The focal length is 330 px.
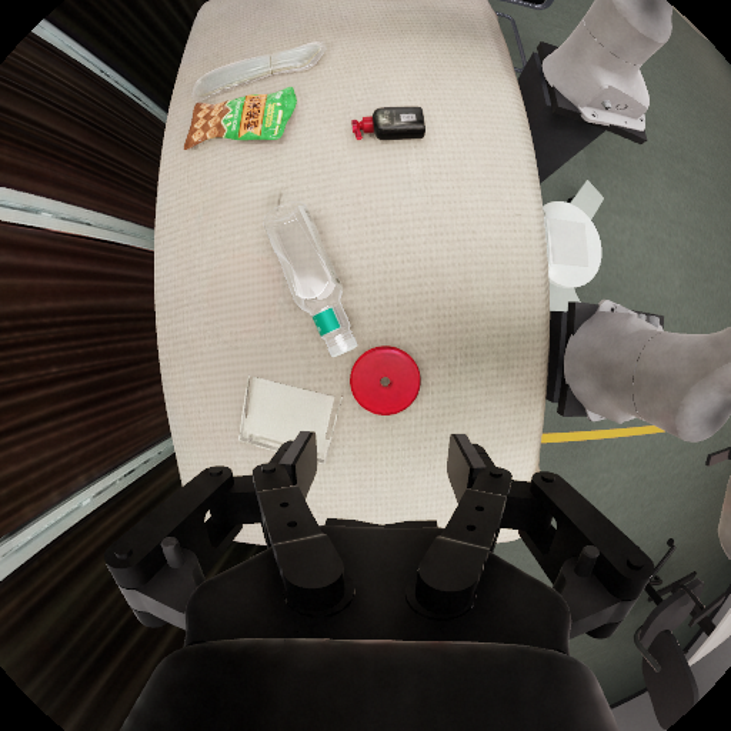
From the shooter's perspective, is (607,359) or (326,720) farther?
(607,359)

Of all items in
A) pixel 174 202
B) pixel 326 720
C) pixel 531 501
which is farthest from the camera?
pixel 174 202

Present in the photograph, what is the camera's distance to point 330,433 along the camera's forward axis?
46.8cm

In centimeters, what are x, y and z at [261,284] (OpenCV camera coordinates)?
(-14.8, -11.5, 44.0)

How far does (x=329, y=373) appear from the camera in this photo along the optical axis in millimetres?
454

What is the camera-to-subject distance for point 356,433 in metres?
0.465

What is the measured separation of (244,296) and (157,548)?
0.428m

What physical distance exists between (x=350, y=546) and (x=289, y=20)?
765 millimetres

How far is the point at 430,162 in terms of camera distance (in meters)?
0.396

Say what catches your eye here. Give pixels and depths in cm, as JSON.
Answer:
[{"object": "red round disc", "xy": [366, 381], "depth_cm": 44.1}, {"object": "rectangular slab", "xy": [279, 416], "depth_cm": 46.6}, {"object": "clear plastic bottle", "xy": [281, 222], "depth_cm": 36.5}, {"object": "black pump bottle", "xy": [386, 119], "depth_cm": 35.7}]

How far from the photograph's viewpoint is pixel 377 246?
0.422m

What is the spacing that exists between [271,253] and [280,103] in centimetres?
24.5

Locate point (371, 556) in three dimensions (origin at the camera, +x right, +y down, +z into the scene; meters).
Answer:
(0.002, 0.045, 0.068)

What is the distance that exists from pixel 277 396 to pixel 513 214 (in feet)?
1.417

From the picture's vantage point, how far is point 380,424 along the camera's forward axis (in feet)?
1.511

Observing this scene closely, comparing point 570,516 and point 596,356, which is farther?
point 596,356

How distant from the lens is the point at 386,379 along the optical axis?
1.475 feet

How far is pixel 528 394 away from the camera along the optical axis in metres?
0.439
